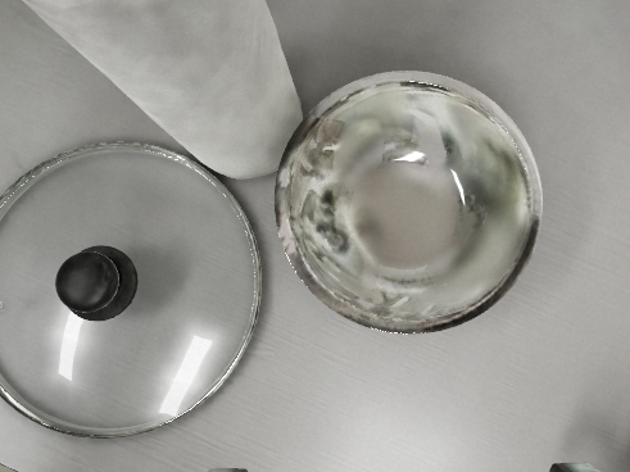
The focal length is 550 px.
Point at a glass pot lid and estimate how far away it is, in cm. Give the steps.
Pixel: (164, 298)
Edges: (2, 398), (219, 182)
Apparent size = sqrt((219 - 2)^2 + (398 - 182)^2) = 306 px
Physical size: about 24.4 cm
Distance = focal length * physical size / apparent size = 550 * 24.4 / 306 = 43.9 cm
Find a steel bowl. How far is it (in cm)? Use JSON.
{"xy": [435, 248], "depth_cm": 47.4}
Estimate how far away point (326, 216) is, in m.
0.463
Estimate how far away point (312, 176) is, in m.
0.444
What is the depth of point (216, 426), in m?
0.451
